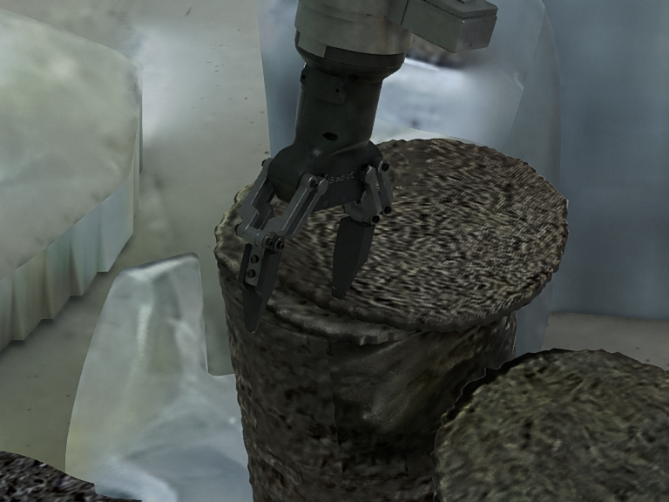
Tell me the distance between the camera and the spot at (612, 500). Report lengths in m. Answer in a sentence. It's 1.22 m away.
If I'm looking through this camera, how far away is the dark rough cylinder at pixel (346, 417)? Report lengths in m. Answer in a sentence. I'd estimate 1.41 m.
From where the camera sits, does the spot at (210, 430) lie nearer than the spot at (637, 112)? yes
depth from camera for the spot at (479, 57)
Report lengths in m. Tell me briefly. Estimated at 2.35 m.
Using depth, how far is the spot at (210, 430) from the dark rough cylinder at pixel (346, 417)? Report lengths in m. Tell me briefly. approx 0.96 m
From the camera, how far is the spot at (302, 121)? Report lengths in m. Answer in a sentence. It's roughly 1.29 m from the lens.
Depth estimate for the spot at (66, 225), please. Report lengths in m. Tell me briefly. Maybe 2.93 m.
